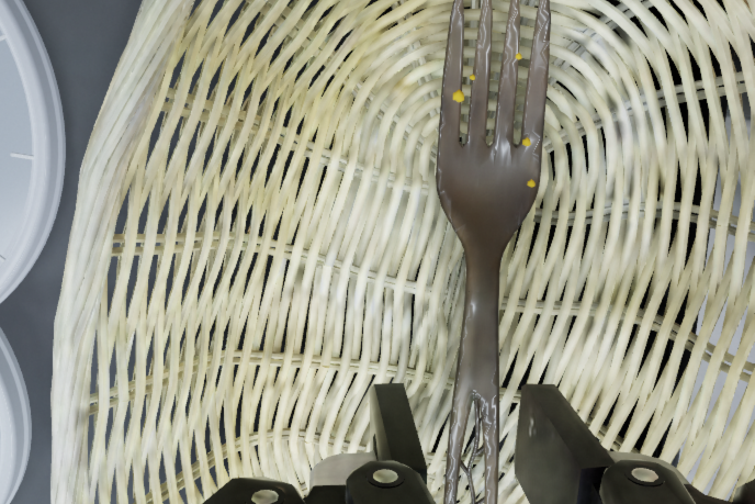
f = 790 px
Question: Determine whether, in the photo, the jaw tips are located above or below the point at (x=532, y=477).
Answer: Above

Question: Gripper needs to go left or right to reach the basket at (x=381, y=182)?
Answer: Left

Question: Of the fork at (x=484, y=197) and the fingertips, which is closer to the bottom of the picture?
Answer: The fingertips

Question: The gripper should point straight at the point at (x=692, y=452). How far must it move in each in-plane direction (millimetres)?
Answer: Right 57 mm, down 13 mm

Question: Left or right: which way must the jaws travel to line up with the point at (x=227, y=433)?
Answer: Left

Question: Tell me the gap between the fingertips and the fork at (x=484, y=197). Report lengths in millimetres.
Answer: 53 mm

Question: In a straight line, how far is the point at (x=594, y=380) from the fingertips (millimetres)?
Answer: 56 mm

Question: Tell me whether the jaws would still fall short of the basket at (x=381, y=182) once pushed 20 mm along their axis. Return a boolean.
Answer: True

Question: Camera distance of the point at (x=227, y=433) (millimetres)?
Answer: 205 mm

